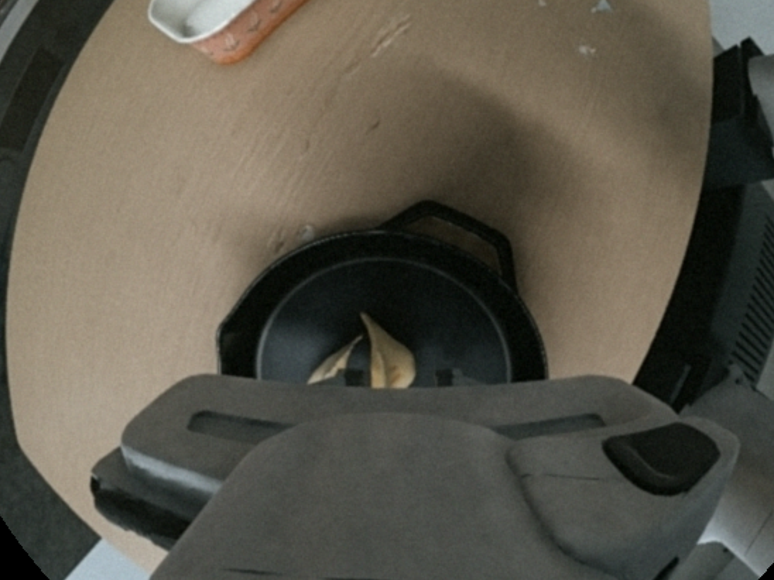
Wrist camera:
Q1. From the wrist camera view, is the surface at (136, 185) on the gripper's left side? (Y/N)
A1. Y

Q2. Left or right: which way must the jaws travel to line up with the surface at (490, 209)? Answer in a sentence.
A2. In the photo, the surface at (490, 209) is found to the right of the gripper.

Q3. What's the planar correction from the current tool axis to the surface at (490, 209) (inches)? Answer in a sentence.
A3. The alignment correction needed for the surface at (490, 209) in the gripper's own frame is 2.4 inches to the right and 4.1 inches up.

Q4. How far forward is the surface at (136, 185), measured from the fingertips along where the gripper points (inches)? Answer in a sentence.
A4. The remaining forward travel before the fingers are even with the surface at (136, 185) is 1.3 inches.

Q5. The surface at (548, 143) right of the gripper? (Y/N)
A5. Y

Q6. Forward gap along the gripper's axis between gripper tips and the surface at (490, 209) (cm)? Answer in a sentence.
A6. The surface at (490, 209) lies ahead of the gripper tips, along the gripper axis, by 3.5 centimeters.

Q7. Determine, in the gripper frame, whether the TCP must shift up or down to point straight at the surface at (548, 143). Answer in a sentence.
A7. To aim directly at the surface at (548, 143), the end effector must shift, in its own frame, up.

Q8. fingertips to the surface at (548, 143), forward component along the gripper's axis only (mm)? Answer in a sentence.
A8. Along the tool axis, the surface at (548, 143) sits beyond the tool tip by 35 millimeters.

